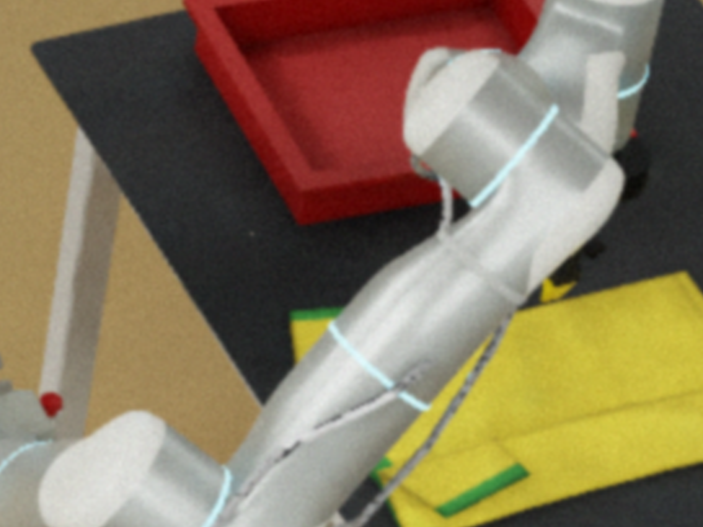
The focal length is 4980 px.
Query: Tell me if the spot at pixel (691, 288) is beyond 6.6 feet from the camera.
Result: yes
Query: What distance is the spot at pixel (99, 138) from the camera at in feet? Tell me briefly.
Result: Looks like 15.4 feet.
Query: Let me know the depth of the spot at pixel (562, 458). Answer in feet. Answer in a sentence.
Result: It's roughly 14.5 feet from the lens.
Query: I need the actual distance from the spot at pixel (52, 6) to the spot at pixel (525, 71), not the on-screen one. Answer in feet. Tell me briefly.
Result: approx 6.9 feet
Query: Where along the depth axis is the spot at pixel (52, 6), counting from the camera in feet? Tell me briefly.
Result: 19.7 feet, roughly.
